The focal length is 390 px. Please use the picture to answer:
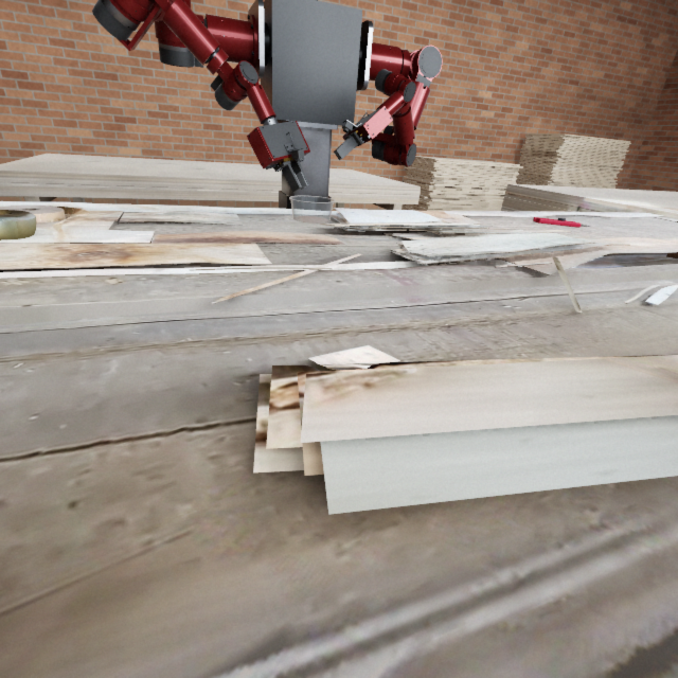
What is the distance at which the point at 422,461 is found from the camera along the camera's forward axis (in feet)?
0.795

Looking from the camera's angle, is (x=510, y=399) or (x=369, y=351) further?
(x=369, y=351)

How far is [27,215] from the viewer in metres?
0.690

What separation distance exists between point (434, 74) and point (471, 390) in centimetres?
145.0

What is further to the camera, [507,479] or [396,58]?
[396,58]

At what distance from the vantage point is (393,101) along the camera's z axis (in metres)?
1.128

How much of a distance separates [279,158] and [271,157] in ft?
0.076

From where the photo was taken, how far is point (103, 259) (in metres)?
0.621

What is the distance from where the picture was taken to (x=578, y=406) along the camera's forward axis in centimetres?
29.8

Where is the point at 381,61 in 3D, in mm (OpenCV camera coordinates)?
(144, -932, 1329)

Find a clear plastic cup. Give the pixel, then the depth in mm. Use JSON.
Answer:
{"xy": [315, 212], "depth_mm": 1067}

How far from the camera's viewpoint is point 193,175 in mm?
2501

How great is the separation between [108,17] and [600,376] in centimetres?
116.2

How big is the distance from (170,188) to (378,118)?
1.740 metres

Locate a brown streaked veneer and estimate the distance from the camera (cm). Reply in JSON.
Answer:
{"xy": [229, 237], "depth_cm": 82.1}

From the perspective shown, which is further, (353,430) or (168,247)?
(168,247)

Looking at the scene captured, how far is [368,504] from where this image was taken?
0.692ft

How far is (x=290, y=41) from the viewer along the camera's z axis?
118.3 centimetres

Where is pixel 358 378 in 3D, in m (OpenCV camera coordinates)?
(0.015, 0.031, 0.307)
